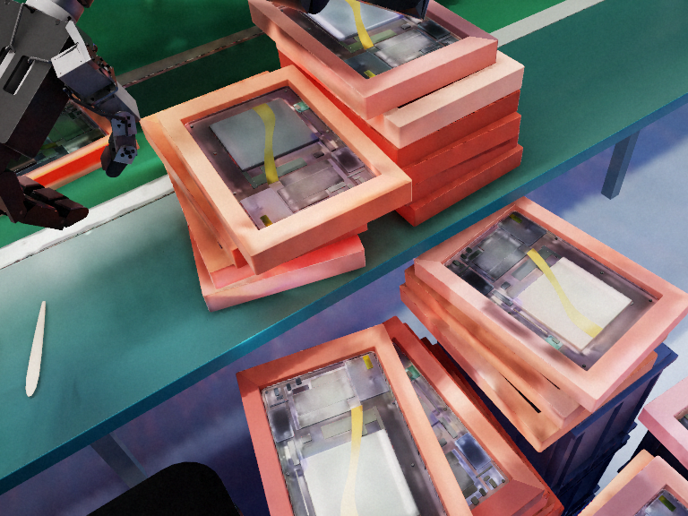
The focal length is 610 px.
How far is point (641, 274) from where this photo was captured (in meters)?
0.836

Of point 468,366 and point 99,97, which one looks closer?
point 99,97

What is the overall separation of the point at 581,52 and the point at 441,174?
519mm

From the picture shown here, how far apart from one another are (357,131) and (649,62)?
2.176 ft

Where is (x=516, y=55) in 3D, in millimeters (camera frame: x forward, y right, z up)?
(1170, 337, 396)

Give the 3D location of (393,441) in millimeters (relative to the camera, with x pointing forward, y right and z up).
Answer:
(774, 64, -234)

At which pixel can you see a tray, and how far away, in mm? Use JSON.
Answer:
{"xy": [316, 232], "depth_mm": 714}

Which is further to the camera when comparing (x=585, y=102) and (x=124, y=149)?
(x=585, y=102)

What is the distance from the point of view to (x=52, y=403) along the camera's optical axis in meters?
0.747

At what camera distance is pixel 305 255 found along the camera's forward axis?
0.820m

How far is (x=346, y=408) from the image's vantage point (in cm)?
80.8

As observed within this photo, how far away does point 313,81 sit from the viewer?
3.004 ft

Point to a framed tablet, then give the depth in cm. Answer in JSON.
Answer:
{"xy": [328, 471], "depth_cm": 75.2}

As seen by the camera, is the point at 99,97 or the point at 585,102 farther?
the point at 585,102

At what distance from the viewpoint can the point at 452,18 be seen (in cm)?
85.8

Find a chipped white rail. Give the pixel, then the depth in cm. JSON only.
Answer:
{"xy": [159, 191], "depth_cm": 98.6}

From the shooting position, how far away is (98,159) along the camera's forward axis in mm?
1037

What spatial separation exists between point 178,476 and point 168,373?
1.132 ft

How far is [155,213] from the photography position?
3.136 feet

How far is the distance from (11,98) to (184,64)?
70.1cm
